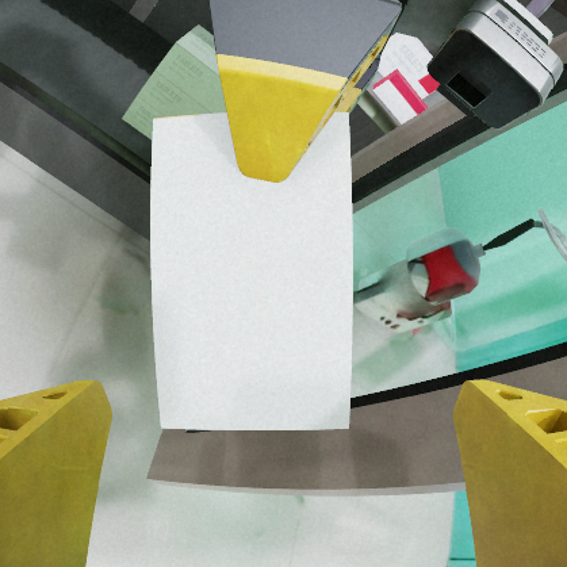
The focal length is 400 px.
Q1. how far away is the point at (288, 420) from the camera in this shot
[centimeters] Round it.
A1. ~13cm

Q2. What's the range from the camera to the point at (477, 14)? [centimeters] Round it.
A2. ~11cm

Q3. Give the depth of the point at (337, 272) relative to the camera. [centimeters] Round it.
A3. ~12cm

